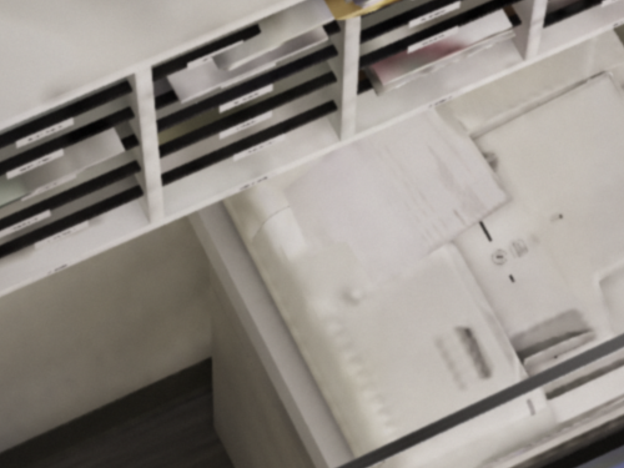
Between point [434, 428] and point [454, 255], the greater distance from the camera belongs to point [454, 255].
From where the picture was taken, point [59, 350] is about 4.5 metres away.
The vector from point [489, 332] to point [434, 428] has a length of 1.7 metres.
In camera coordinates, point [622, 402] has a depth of 3.8 metres.
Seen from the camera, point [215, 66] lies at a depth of 3.2 metres.
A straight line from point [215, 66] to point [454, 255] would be 0.6 metres long.
